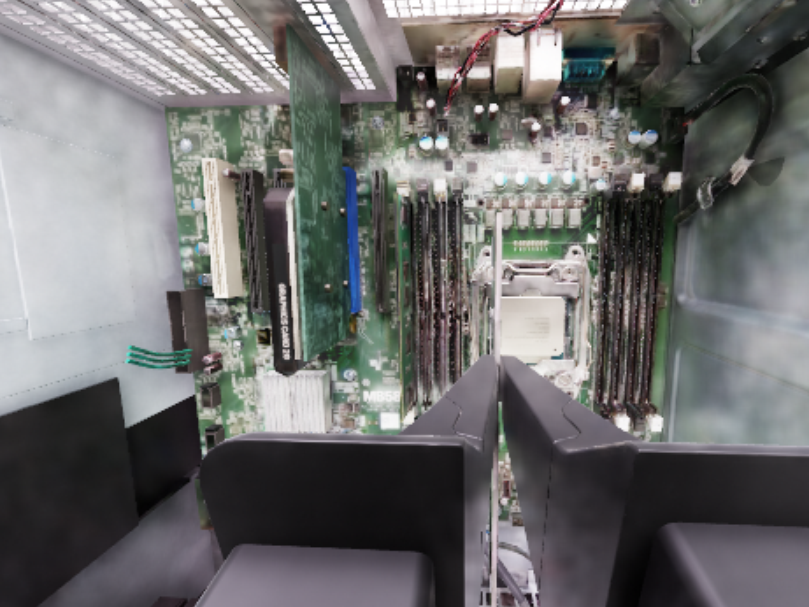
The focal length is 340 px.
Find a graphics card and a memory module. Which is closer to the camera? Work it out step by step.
Graphics card: pixel (318, 174), depth ≈ 17.2 cm
Memory module: pixel (406, 381), depth ≈ 21.3 cm
Compare the depths: 17.2 < 21.3
Closer: graphics card
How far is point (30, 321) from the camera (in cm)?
15.8
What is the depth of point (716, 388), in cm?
18.5
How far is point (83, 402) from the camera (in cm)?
17.5
